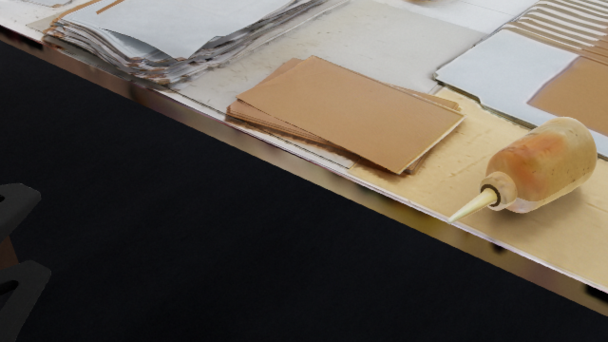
Input: I want to know how far the translucent amber glue bottle near (559, 163) is from the camera. Tell me briefly.
Output: Depth: 0.599 m.
Input: How far away from the viewer does the spot at (517, 8) sit? Tell me briefly.
Output: Estimated at 0.992 m.
Input: the depth at the spot at (233, 90)? Tell me briefly.
Output: It's about 0.780 m away.
Input: What's the distance from my viewpoint to the spot at (319, 96)? Tell me briefly.
Output: The camera is 0.763 m from the spot at (319, 96).
